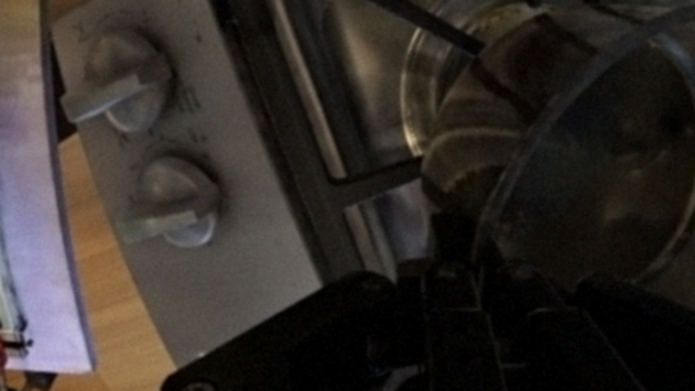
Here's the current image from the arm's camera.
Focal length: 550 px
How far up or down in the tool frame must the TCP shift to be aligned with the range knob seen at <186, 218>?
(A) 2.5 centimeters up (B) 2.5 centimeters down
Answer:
(B) 2.5 centimeters down
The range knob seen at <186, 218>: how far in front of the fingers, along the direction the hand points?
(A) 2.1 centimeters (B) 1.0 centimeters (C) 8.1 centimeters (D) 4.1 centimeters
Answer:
(C) 8.1 centimeters
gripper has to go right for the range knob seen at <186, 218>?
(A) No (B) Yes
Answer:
(A) No
